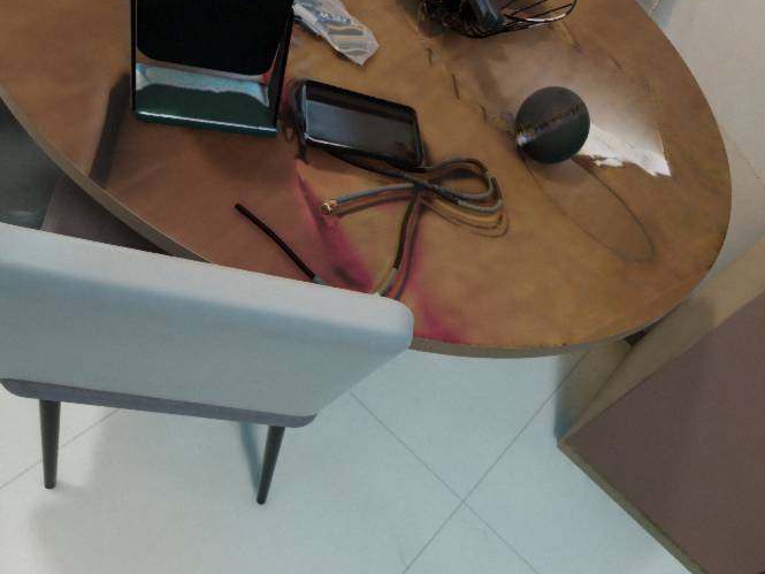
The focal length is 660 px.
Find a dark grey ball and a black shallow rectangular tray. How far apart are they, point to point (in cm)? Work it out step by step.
Dark grey ball: at (543, 121), depth: about 85.0 cm
Black shallow rectangular tray: at (327, 119), depth: about 79.3 cm
Gap in the image plane: about 27.0 cm
Depth gap = 85.0 - 79.3 = 5.7 cm
Straight-line distance = sqrt(gap in the image plane^2 + depth gap^2) = sqrt(27.0^2 + 5.7^2) = 27.6 cm
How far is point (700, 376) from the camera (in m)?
1.268
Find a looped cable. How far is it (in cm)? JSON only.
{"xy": [442, 192], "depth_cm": 79.1}
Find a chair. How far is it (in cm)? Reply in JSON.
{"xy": [121, 300], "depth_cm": 49.6}
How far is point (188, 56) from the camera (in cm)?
71.2
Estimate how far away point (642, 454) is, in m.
1.475
